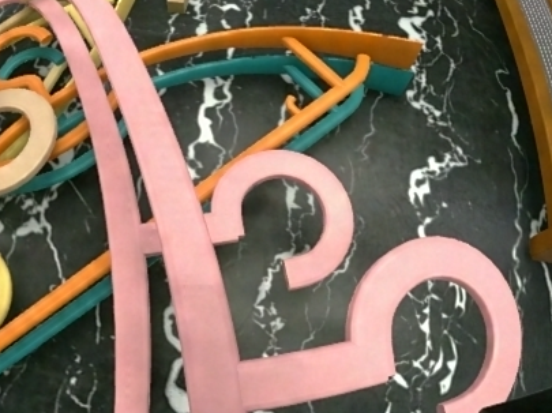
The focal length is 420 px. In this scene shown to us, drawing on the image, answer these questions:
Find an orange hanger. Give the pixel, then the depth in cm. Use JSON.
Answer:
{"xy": [349, 40], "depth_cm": 25.8}

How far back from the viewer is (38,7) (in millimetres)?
235

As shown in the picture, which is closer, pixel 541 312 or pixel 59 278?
pixel 59 278

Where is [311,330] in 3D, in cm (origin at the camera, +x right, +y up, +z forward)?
(2.2, -7.2, 24.1)

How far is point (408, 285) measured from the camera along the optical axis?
0.136m

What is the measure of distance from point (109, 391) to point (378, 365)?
16.2 centimetres

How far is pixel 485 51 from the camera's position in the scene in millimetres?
346

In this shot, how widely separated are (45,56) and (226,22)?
14.3cm

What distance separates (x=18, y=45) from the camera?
0.934 ft

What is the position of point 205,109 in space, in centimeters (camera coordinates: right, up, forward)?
(-4.8, 6.6, 28.3)

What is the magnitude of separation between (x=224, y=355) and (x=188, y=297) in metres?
0.020

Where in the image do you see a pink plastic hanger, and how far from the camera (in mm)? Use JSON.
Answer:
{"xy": [217, 364], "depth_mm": 117}

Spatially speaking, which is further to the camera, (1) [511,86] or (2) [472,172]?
(1) [511,86]

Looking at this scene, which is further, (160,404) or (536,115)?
(536,115)

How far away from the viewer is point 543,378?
0.249 meters

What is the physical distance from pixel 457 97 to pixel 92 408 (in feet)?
1.118

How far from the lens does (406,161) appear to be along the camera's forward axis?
0.290 m

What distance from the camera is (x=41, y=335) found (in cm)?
19.2

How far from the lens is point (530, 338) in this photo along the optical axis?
258mm
